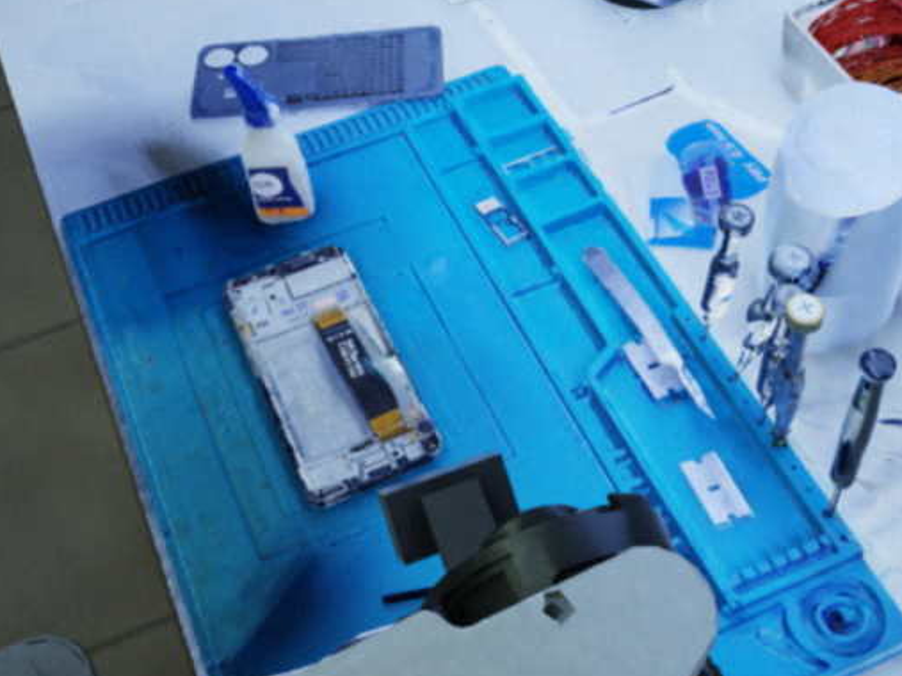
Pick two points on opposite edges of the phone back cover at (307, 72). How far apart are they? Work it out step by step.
Actual size ≈ 16.6 cm
Opposite edges: (194, 83), (442, 61)
Apparent size = sqrt((442 - 194)^2 + (83 - 61)^2) = 249 px
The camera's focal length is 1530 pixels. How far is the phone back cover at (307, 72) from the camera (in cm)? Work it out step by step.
Depth = focal length * actual size / apparent size = 1530 * 16.6 / 249 = 102.0 cm
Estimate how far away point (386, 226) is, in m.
0.91
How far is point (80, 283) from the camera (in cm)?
89.2
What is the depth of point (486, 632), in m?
0.32
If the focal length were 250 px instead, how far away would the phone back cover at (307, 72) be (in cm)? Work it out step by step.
Depth = focal length * actual size / apparent size = 250 * 16.6 / 249 = 16.7 cm
